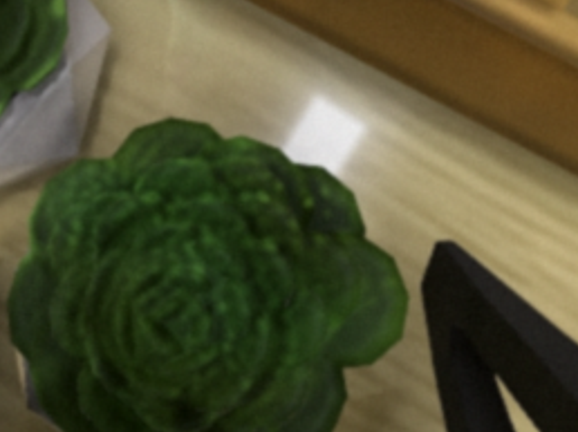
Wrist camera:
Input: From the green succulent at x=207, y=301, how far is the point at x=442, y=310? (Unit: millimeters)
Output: Around 44mm
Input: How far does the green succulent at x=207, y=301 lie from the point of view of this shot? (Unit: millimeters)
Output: Around 96mm
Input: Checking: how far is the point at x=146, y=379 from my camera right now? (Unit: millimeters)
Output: Around 95mm
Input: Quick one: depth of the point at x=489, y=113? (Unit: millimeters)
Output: Around 146mm
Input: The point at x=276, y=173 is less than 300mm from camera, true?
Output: Yes
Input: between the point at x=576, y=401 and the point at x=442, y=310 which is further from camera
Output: The point at x=442, y=310
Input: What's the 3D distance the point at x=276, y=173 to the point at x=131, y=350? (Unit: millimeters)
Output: Around 40mm
